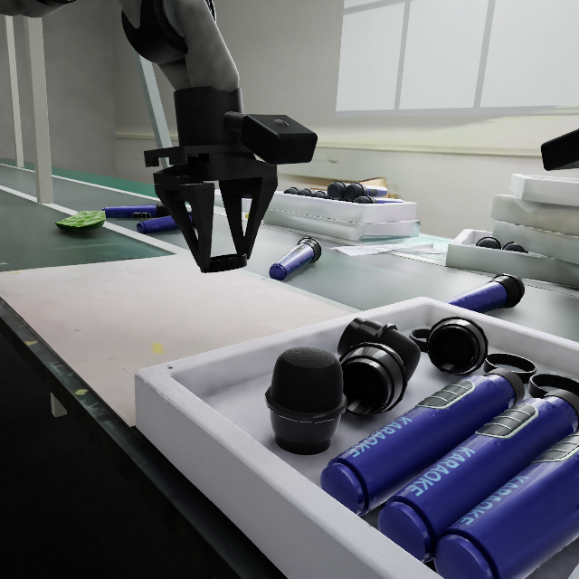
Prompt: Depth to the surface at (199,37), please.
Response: 0.375 m

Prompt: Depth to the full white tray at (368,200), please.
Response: 1.297 m

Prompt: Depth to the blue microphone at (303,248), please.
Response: 0.928 m

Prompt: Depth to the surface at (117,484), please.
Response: 1.445 m

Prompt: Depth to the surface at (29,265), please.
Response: 0.816 m

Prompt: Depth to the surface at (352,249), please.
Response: 1.141 m

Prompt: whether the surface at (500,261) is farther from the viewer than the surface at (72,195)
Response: nope

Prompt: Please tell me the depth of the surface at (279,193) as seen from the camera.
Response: 1.437 m

